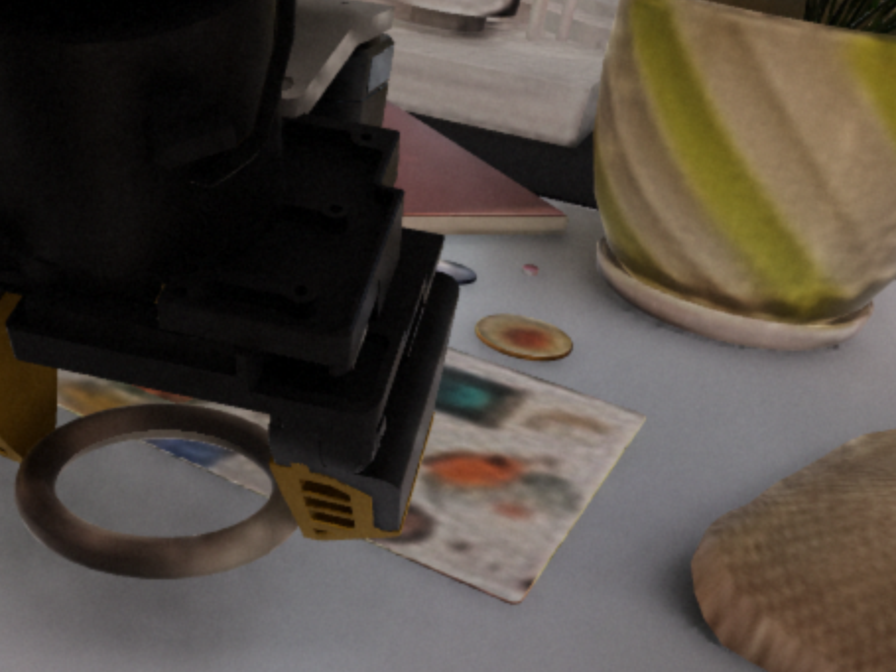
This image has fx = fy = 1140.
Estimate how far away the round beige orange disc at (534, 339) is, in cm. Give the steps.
True size ≈ 4.6 cm
Endpoints: (474, 325), (572, 349)
Apparent size = √((572 - 474)² + (349 - 325)²) = 101 px
Distance from the camera = focal length · true size / apparent size = 1140 · 4.6 / 101 = 51.9 cm
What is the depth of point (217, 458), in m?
0.398
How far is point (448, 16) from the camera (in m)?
1.149
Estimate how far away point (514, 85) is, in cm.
100.1
